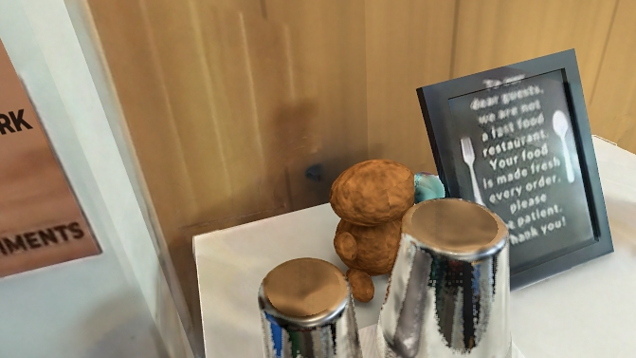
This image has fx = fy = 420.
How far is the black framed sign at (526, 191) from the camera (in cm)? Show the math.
Actual span ≈ 17.2 cm
Endpoints: (495, 68), (548, 278)
Apparent span = √((548 − 495)² + (278 − 68)²) = 217 px
Depth = focal length × actual span ÷ apparent span = 420 × 17.2 ÷ 217 = 33.3 cm
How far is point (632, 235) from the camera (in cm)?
36.4
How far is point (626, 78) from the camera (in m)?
0.520
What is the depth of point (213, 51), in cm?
39.3
